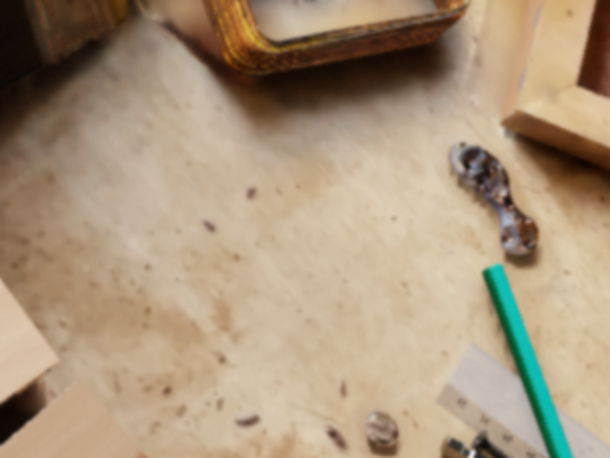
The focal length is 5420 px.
**Question:** How much distance separates the camera from the point at [451, 222]? A rough figure will do.
**Answer:** 1.9 m.

**Question:** How much distance separates the camera from the point at [360, 72]? A rough figure will do.
**Answer:** 1.9 m.

**Question:** How much distance separates the camera from the point at [81, 281]? A rough figure will do.
**Answer:** 1.8 m.

**Question:** How much distance separates the camera from the point at [330, 20]? A rough figure will do.
**Answer:** 1.9 m.

